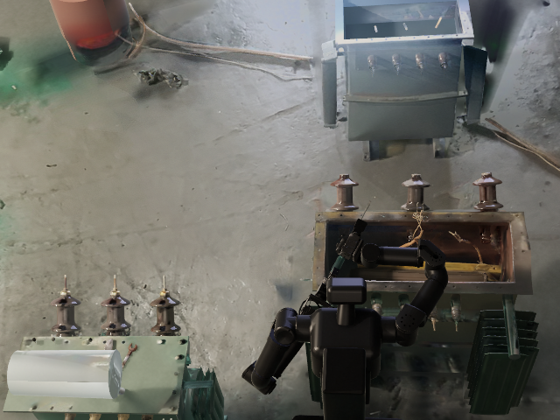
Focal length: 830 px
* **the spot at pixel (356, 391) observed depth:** 2.82 m
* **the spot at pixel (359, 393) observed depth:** 2.82 m
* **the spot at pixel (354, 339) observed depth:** 3.03 m
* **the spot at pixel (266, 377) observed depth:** 3.23 m
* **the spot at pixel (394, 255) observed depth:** 3.27 m
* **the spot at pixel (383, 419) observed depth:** 4.07 m
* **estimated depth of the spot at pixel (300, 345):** 3.38 m
